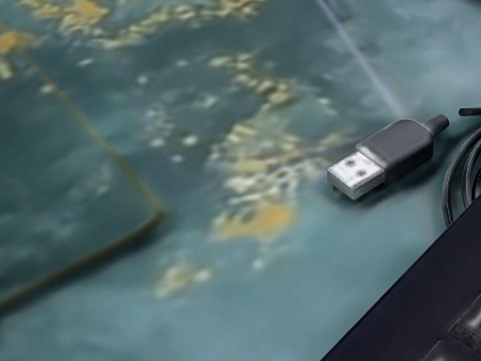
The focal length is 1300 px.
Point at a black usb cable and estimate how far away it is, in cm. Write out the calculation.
Pixel: (382, 152)
Endpoints: (377, 132), (403, 176)
Span in pixels = √((403 − 377)² + (176 − 132)²) = 51 px
Actual span ≈ 1.6 cm
Depth = focal length × actual span ÷ span in pixels = 1300 × 1.6 ÷ 51 = 40.8 cm
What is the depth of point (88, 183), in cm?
38.1
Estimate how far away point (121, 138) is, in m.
0.397
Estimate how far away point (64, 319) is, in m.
0.341
